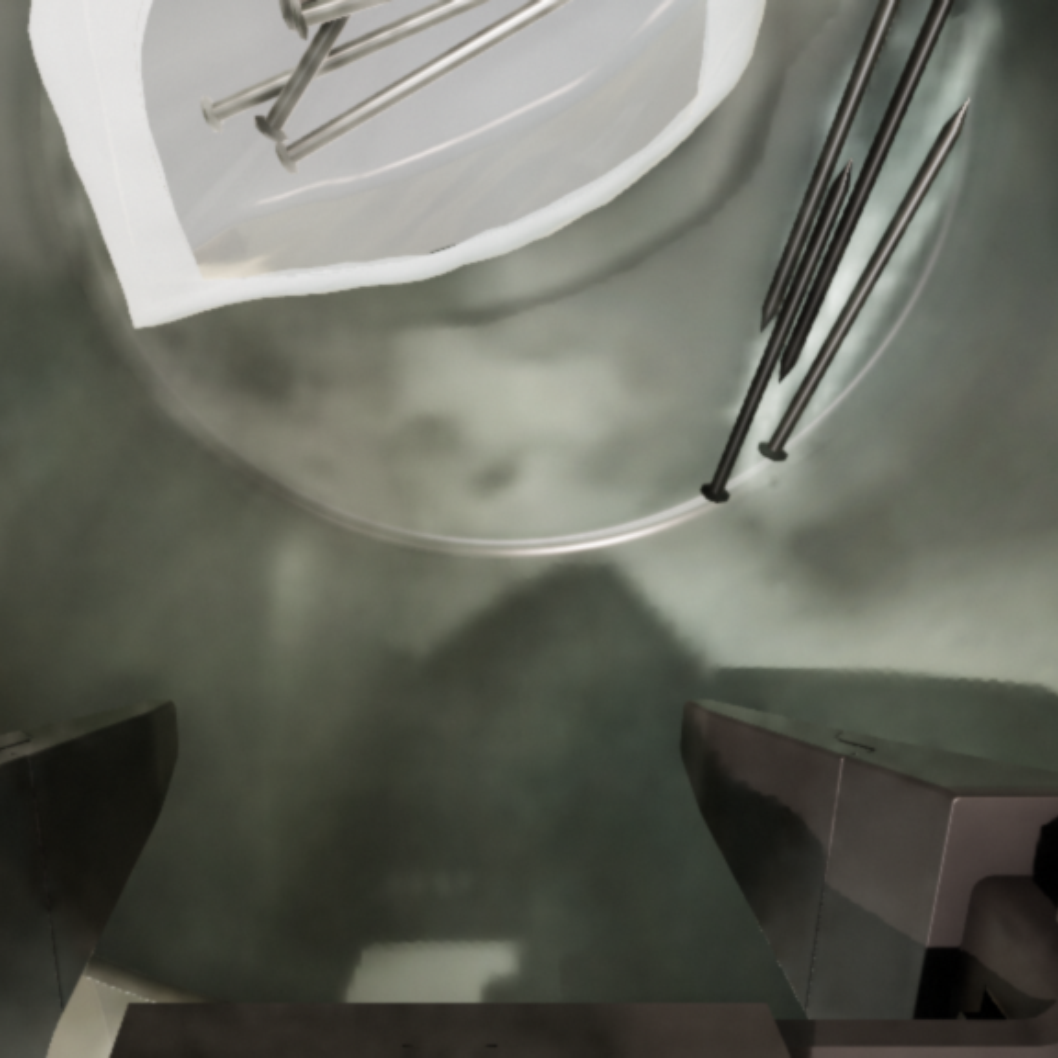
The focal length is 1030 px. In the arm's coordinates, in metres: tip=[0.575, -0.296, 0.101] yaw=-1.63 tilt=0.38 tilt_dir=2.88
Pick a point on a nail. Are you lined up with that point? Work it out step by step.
Nail: pixel (434, 70)
Where the gripper would land: (452, 472)
Gap right in the image: about -0.004 m
Gap up in the image: about 0.087 m
Image right, in the arm's axes = (cos(yaw), sin(yaw)) = (cos(-1.63), sin(-1.63)) = (-0.059, -0.998)
Image up, in the arm's axes = (-sin(yaw), cos(yaw)) = (0.998, -0.059)
Move = gap right * image right + gap up * image up = -0.004 * (-0.059, -0.998) + 0.087 * (0.998, -0.059) = (0.087, -0.001) m
Target = tip + move = (0.575, -0.296) + (0.087, -0.001) = (0.662, -0.297) m
Distance to move = sqrt(0.087^2 + (-0.001)^2) = 0.087 m
Lined up (within 0.02 m)? 0.087 >= 0.02, so no
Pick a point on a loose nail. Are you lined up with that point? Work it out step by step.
Loose nail: pixel (803, 278)
Where the gripper would land: (452, 472)
Gap right in the image: about 0.065 m
Gap up in the image: about 0.051 m
Image right, in the arm's axes = (cos(yaw), sin(yaw)) = (cos(-1.63), sin(-1.63)) = (-0.059, -0.998)
Image up, in the arm's axes = (-sin(yaw), cos(yaw)) = (0.998, -0.059)
Move = gap right * image right + gap up * image up = 0.065 * (-0.059, -0.998) + 0.051 * (0.998, -0.059) = (0.047, -0.068) m
Target = tip + move = (0.575, -0.296) + (0.047, -0.068) = (0.622, -0.364) m
Distance to move = sqrt(0.047^2 + (-0.068)^2) = 0.083 m
Lined up (within 0.02 m)? 0.083 >= 0.02, so no
